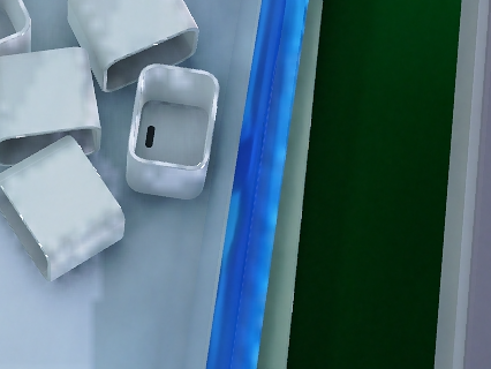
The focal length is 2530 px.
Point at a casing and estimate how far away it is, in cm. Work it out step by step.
Pixel: (87, 221)
Opposite edges: (28, 156), (89, 257)
Apparent size = sqrt((89 - 28)**2 + (257 - 156)**2) = 118 px
Real size ~ 4.2 cm
Distance = focal length * real size / apparent size = 2530 * 4.2 / 118 = 90.1 cm
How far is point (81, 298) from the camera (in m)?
0.908
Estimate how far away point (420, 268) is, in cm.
93.0
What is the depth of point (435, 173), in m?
0.944
